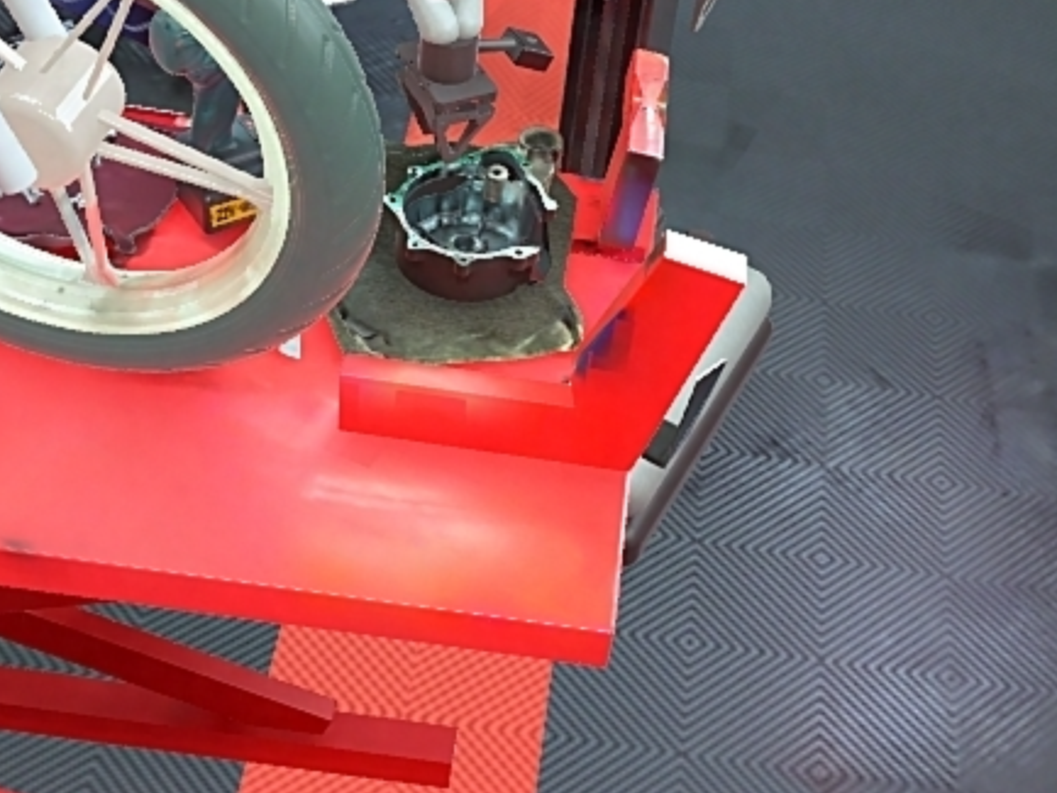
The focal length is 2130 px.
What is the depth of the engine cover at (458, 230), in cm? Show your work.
Actual span ≈ 16.4 cm
Edge pixels: (393, 253), (549, 200)
Span in pixels = √((549 - 393)² + (253 - 200)²) = 165 px
Depth = focal length · actual span / span in pixels = 2130 · 16.4 / 165 = 211.7 cm
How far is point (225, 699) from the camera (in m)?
2.390
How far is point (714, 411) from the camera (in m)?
2.828
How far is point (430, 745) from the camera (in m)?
2.433
